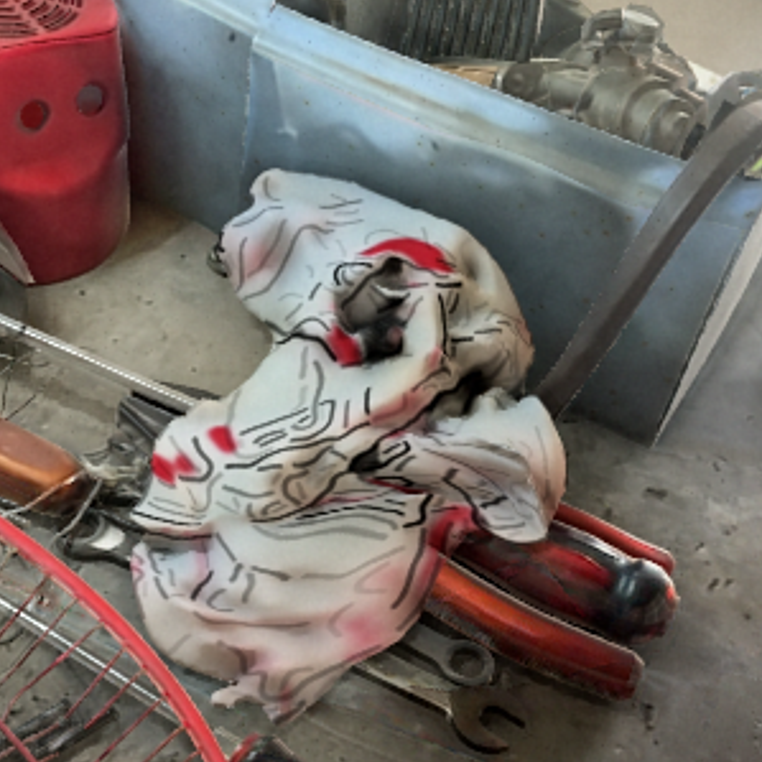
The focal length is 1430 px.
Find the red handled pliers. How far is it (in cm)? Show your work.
Location: (460, 595)
Opposite edges: (433, 586), (636, 687)
Span in pixels = √((636 − 433)² + (687 − 586)²) = 227 px
Physical span ≈ 7.9 cm
Distance from the camera = focal length × physical span ÷ span in pixels = 1430 × 7.9 ÷ 227 = 49.8 cm
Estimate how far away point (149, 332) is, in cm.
58.9
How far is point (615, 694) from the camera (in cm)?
50.0
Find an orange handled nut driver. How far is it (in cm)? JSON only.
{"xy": [16, 467], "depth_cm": 50.3}
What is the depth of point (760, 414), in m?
0.62
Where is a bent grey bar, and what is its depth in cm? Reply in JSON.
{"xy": [722, 149], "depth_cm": 47.6}
